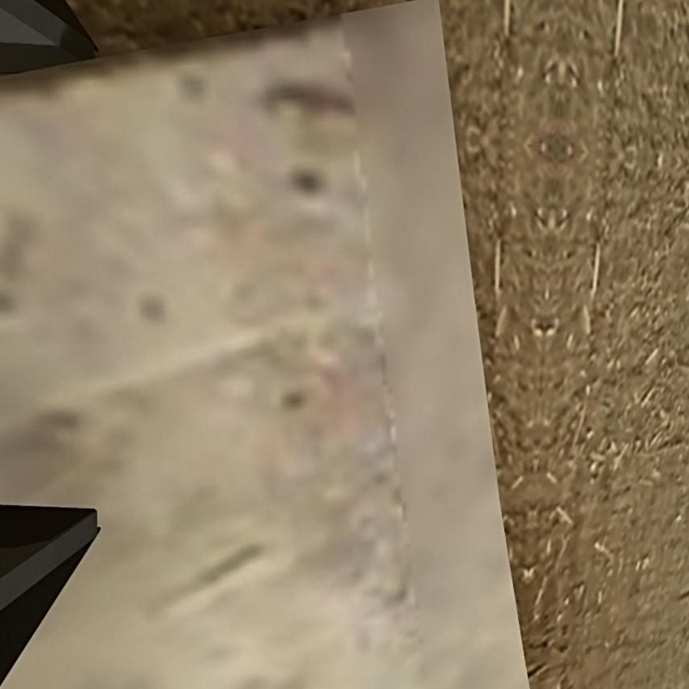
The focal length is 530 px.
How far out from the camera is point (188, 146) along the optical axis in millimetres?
124

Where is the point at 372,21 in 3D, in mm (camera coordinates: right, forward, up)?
(7, 124, 81)

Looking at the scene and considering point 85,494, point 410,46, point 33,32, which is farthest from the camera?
point 85,494

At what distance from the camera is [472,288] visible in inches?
6.33

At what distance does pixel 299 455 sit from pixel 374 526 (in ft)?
0.134

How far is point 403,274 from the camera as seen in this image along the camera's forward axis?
0.500 ft

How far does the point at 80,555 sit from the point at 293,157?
0.108m

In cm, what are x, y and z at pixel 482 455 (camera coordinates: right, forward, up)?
(4.8, 18.6, -3.8)

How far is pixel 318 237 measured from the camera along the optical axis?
141 millimetres

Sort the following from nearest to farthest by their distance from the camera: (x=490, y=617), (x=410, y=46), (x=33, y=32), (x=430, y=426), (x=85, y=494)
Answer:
(x=33, y=32)
(x=410, y=46)
(x=85, y=494)
(x=430, y=426)
(x=490, y=617)

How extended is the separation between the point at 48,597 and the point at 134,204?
3.45 inches

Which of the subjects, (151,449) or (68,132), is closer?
(68,132)

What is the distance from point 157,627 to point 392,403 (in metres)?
0.097

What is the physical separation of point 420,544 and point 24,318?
142 millimetres

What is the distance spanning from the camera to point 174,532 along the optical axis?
16.2 cm

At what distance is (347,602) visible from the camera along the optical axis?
0.630 ft

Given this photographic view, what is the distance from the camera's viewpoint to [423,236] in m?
0.150

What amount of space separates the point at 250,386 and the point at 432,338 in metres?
0.056

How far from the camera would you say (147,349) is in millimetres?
140

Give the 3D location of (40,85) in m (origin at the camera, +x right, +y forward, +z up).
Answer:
(-0.065, 0.112, 0.056)

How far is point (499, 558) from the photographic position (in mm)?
207

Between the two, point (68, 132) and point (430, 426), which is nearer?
point (68, 132)
